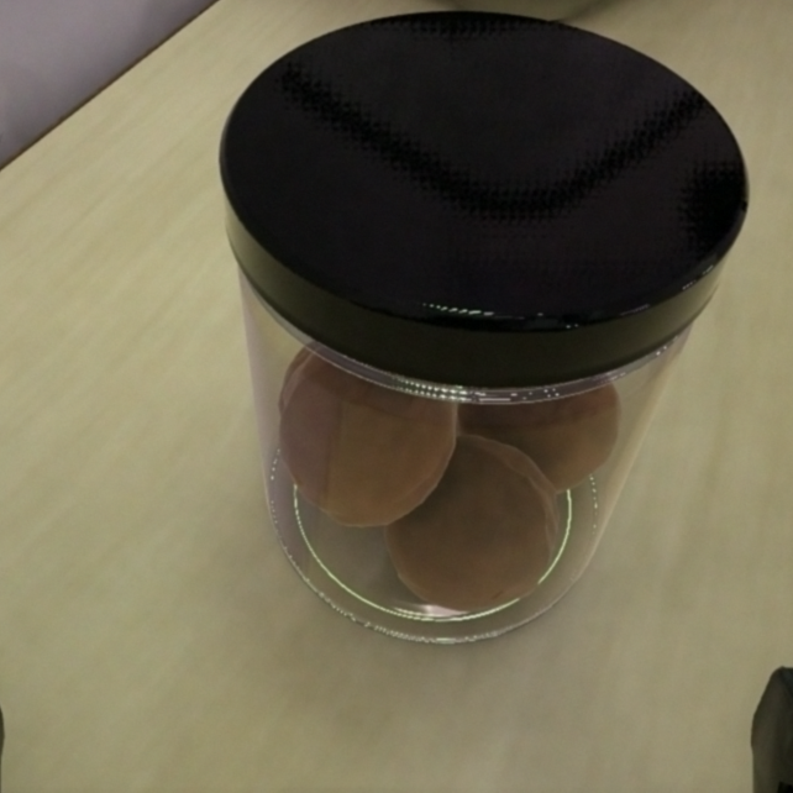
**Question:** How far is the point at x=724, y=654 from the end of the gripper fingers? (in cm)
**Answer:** 11 centimetres.

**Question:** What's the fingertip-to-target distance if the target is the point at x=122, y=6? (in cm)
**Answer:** 30 centimetres.

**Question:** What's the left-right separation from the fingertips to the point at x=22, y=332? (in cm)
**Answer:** 10 centimetres to the left.

